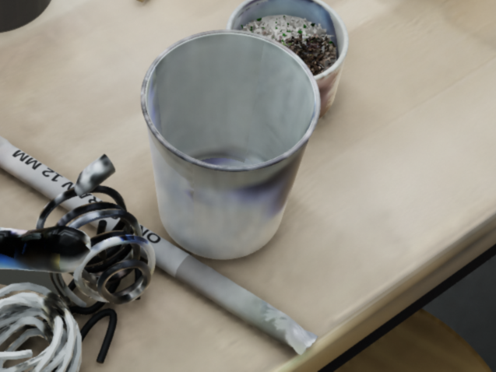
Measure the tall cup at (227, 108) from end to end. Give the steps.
Actual size ≈ 13.7 cm
Edges: (177, 243), (255, 33)
Size in the image = √((255 − 177)² + (243 − 33)²) = 224 px
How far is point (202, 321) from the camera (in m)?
0.695
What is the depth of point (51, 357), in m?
0.626
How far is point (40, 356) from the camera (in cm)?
62.9
